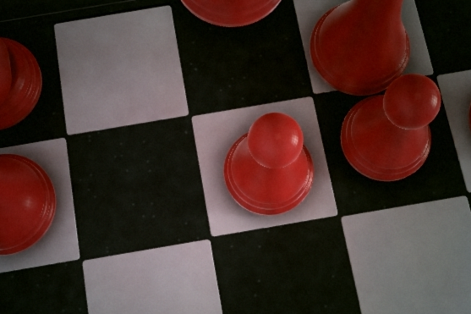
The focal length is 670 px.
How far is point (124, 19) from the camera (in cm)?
12.1
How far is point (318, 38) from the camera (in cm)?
11.5
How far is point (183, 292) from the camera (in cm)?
10.9
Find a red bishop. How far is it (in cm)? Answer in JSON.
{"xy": [18, 186], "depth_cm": 10.4}
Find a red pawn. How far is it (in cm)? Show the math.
Position in the image: (369, 142)
Edges: (375, 95), (419, 167)
Apparent size = √((419 - 375)² + (167 - 95)²) = 84 px
Real size ≈ 1.4 cm
Distance = focal length · real size / apparent size = 670 · 1.4 / 84 = 11.2 cm
